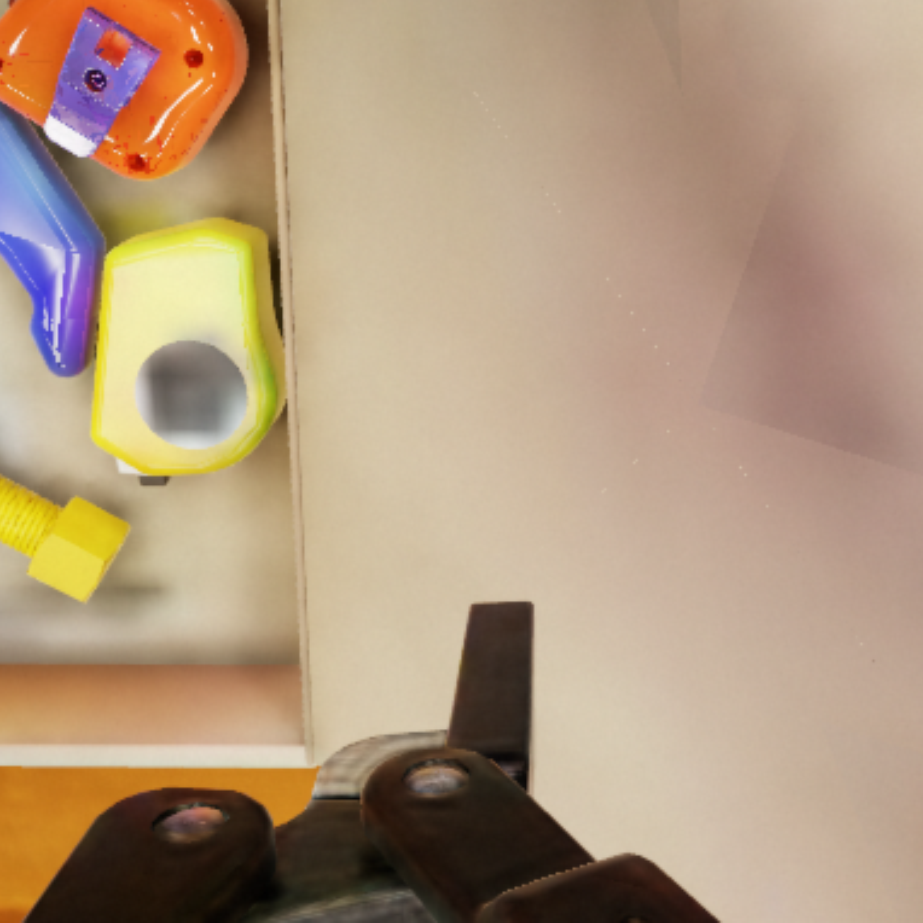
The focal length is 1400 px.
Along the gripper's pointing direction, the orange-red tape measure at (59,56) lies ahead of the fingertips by 211 mm.
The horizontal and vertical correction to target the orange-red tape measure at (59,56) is 156 mm to the left and 66 mm up.
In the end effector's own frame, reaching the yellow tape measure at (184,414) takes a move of 135 mm to the left, 29 mm down and 220 mm forward.
